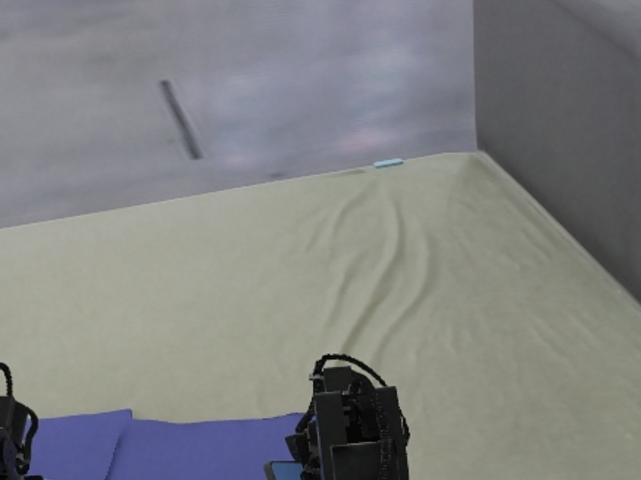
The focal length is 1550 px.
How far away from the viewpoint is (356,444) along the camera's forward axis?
1.726m

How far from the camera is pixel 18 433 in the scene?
2.093 metres

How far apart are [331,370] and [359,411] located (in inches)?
10.86

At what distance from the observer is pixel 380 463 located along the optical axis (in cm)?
164.6

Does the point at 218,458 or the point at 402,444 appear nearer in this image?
the point at 402,444

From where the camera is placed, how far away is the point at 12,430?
6.844 feet

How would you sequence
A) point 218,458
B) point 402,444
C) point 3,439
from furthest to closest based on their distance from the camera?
point 218,458 > point 3,439 > point 402,444

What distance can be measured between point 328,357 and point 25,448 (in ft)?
1.474

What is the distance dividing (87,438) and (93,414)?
6.7 centimetres

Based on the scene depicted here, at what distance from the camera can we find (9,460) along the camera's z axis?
2018 mm

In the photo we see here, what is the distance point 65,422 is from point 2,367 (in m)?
0.324

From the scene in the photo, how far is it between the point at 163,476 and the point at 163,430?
4.72 inches

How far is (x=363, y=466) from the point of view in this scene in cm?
164.4

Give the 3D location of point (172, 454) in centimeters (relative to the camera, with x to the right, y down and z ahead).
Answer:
(-22.6, 32.9, 239.0)

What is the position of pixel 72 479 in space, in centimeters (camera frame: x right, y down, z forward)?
(-36.9, 35.7, 232.8)

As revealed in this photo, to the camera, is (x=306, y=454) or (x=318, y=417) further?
(x=306, y=454)

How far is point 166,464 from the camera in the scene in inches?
93.16

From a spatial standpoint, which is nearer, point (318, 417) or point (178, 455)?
point (318, 417)

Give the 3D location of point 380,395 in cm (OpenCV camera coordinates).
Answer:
(6.5, 17.0, 169.3)

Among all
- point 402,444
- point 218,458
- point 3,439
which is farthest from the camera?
point 218,458

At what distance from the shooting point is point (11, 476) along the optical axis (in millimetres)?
2057

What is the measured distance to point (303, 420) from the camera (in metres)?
1.903

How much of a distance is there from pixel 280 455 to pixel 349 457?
73.0 cm
